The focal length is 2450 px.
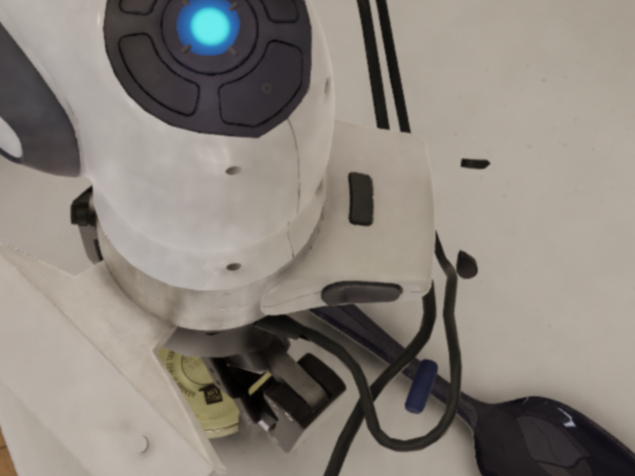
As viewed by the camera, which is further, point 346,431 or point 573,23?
point 573,23

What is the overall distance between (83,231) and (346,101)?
0.18 meters

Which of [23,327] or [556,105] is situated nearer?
[23,327]

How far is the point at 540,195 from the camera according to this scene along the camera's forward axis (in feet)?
3.87

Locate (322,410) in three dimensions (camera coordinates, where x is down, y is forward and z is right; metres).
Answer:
(0.072, 1.016, 0.002)

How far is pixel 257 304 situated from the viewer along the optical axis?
0.93 meters

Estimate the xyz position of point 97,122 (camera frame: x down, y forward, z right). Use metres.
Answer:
(-0.039, 0.821, -0.074)

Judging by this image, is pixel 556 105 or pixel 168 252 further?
pixel 556 105

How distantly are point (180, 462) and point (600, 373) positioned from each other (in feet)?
0.96

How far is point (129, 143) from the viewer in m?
0.81

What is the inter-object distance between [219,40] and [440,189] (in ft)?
1.29

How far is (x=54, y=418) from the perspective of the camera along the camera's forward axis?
934mm

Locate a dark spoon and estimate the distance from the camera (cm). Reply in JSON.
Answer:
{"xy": [546, 440], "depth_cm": 112.8}

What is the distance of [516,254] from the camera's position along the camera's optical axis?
1.17m

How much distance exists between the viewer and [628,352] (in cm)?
115.1

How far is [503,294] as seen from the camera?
1.16 m

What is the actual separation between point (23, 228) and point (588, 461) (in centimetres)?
28.7

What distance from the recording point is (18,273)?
0.94m
